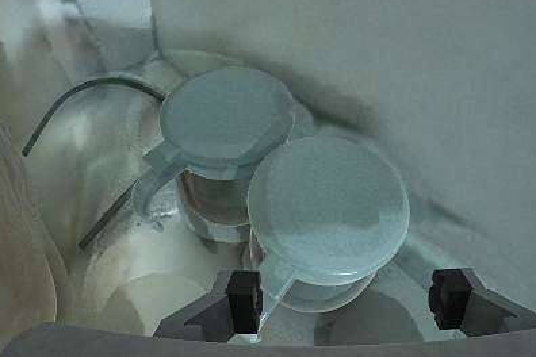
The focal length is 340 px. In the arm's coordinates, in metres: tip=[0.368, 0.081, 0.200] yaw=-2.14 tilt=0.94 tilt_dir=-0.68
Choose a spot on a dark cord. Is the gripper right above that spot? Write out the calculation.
Dark cord: at (136, 84)
Going straight down, the gripper lands at: (308, 335)
Gap right in the image ~ -0.183 m
Gap up in the image ~ 0.227 m
Image right, in the arm's axes = (cos(yaw), sin(yaw)) = (cos(-2.14), sin(-2.14)) = (-0.539, -0.842)
Image up, in the arm's axes = (-sin(yaw), cos(yaw)) = (0.842, -0.539)
Move = gap right * image right + gap up * image up = -0.183 * (-0.539, -0.842) + 0.227 * (0.842, -0.539) = (0.290, 0.032) m
Target = tip + move = (0.368, 0.081) + (0.290, 0.032) = (0.658, 0.113) m
Length of the move = sqrt(0.290**2 + 0.032**2) = 0.292 m
Lined up (within 0.02 m)? 0.292 >= 0.02, so no
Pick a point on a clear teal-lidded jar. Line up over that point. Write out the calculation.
Clear teal-lidded jar: at (311, 227)
Going straight down, the gripper lands at: (308, 335)
Gap right in the image ~ -0.011 m
Gap up in the image ~ 0.036 m
Image right, in the arm's axes = (cos(yaw), sin(yaw)) = (cos(-2.14), sin(-2.14)) = (-0.539, -0.842)
Image up, in the arm's axes = (-sin(yaw), cos(yaw)) = (0.842, -0.539)
Move = gap right * image right + gap up * image up = -0.011 * (-0.539, -0.842) + 0.036 * (0.842, -0.539) = (0.036, -0.010) m
Target = tip + move = (0.368, 0.081) + (0.036, -0.010) = (0.404, 0.071) m
Length of the move = sqrt(0.036**2 + (-0.010)**2) = 0.037 m
Lined up already (within 0.02 m)? 0.037 >= 0.02, so no
